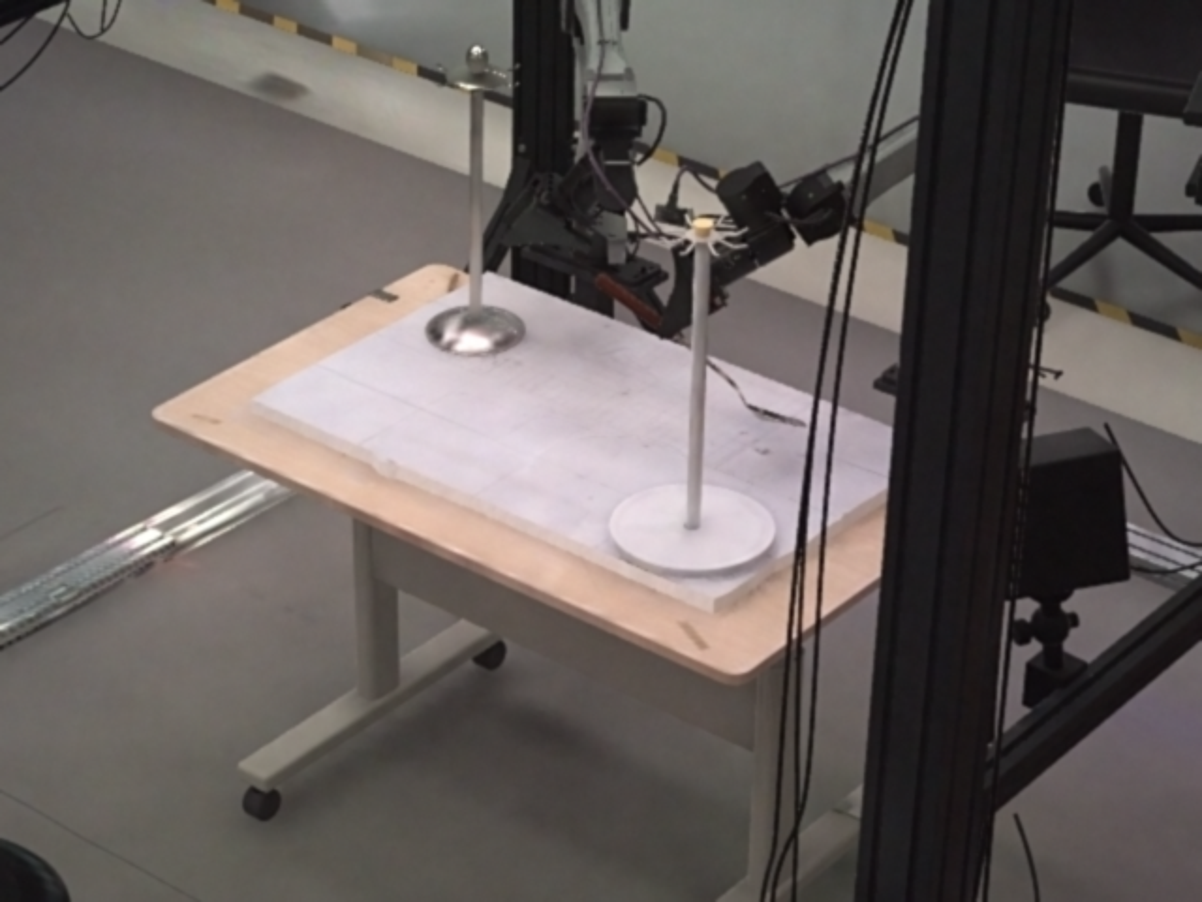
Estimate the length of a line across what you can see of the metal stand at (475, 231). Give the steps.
Physical span ≈ 44.4 cm
Edge pixels: (475, 45), (475, 356)
Span in the image = 356 − 45 = 311 px
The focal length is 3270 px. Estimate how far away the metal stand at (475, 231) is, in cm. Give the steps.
Distance = focal length × physical span ÷ span in the image = 3270 × 44.4 ÷ 311 = 466.8 cm
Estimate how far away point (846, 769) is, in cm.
480.0
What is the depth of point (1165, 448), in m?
5.653
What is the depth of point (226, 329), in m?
5.962
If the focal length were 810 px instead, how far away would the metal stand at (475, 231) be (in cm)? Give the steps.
Distance = focal length × physical span ÷ span in the image = 810 × 44.4 ÷ 311 = 115.6 cm
